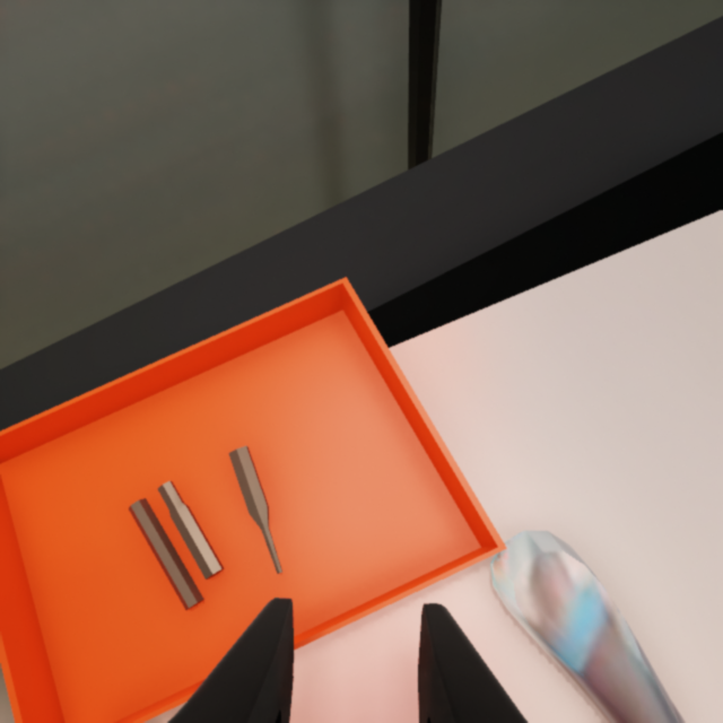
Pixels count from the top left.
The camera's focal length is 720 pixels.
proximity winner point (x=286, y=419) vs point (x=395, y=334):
point (x=286, y=419)
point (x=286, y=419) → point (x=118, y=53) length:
22.1 centimeters
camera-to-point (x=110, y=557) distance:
16.5 centimeters
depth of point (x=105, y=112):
34.0 centimeters
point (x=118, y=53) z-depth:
31.2 centimeters
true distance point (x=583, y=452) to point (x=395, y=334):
8.0 centimeters
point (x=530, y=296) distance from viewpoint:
18.1 centimeters
